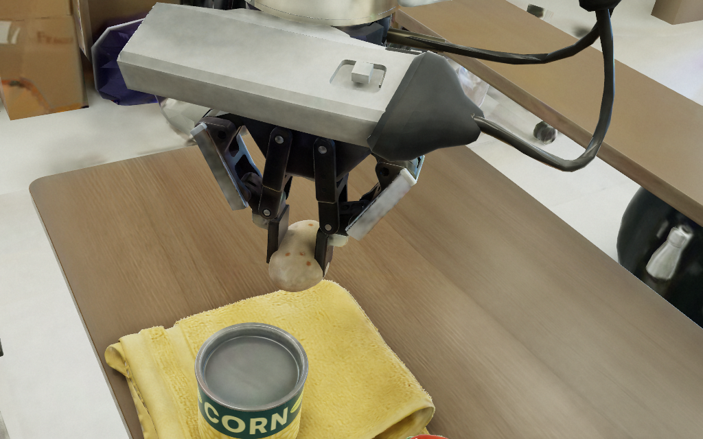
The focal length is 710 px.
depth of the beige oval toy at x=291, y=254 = 45.0cm.
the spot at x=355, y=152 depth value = 40.1cm.
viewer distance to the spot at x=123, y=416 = 47.5cm.
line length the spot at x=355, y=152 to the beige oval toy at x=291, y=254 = 8.7cm.
